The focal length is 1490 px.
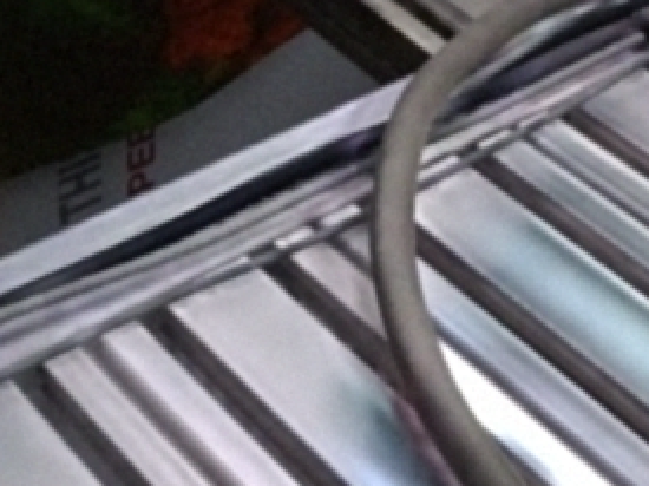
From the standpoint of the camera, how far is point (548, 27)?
20.42 inches

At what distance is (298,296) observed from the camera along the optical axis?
428mm

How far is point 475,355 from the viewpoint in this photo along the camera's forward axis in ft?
1.31

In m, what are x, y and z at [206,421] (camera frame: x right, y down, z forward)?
(-0.030, 0.045, 0.373)

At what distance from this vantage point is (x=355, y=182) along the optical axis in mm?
449

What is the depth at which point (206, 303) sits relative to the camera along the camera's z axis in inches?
15.96

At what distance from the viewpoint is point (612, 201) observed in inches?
17.94

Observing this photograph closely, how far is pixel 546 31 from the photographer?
50.1cm

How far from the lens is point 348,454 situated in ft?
1.21

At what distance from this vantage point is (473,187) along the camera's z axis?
45.2 cm
